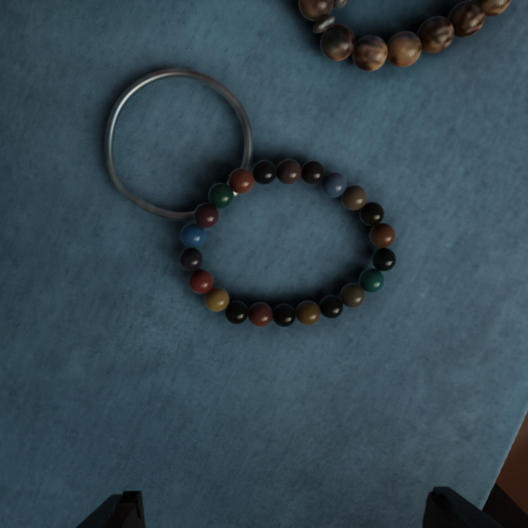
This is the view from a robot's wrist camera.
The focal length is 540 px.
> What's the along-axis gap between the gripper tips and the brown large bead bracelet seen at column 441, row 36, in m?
Approximately 0.116 m
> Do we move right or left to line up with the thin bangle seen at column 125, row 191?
Left
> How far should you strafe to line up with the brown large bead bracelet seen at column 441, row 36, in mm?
53 mm to the right
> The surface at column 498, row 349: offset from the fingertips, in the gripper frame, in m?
0.081 m to the right, 0.022 m down and 0.100 m forward
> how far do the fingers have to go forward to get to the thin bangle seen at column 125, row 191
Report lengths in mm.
Approximately 106 mm
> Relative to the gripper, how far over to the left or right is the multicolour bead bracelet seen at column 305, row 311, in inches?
0.5 in to the right
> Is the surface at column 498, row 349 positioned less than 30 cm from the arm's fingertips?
Yes
